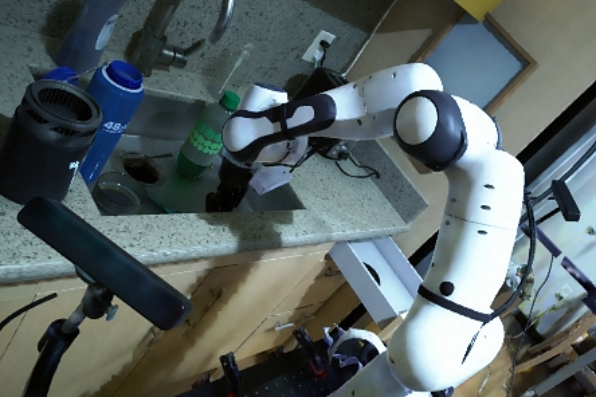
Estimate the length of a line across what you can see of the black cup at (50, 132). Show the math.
True size: about 19.6 cm
Endpoints: (16, 202), (74, 85)
Size in pixels = sqrt((74 - 16)^2 + (202 - 85)^2) = 131 px
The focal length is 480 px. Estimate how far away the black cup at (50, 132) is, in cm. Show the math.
Depth = focal length * true size / size in pixels = 480 * 19.6 / 131 = 71.8 cm
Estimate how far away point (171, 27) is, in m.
1.21
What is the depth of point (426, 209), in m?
1.57
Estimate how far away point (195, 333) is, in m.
1.30
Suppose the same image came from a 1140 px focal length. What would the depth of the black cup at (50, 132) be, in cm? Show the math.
Depth = focal length * true size / size in pixels = 1140 * 19.6 / 131 = 170.6 cm
